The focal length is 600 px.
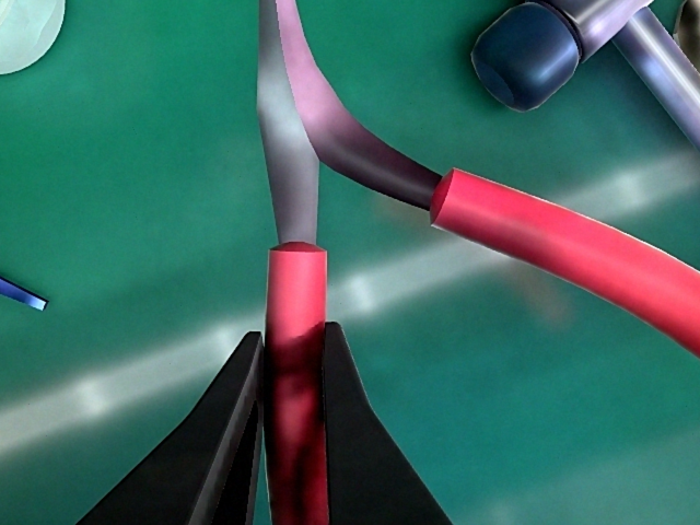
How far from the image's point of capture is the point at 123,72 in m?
0.20

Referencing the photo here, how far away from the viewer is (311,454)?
131mm

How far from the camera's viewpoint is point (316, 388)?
13.2cm

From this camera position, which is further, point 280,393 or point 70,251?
point 70,251

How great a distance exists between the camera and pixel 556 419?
0.22 meters

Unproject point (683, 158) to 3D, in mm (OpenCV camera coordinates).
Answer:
(116, -36, 211)

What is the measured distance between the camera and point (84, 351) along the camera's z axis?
20.7cm

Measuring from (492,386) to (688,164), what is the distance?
103 mm

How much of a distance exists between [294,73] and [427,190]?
0.04m

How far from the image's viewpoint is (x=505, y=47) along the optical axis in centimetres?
17.6

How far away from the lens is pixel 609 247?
5.02 inches

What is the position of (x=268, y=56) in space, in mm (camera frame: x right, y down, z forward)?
(-18, -44, 129)

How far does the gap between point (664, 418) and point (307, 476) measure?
153 millimetres

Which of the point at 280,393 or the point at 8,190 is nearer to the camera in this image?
the point at 280,393

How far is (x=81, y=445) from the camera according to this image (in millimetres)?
211

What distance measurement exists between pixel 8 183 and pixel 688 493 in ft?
0.87
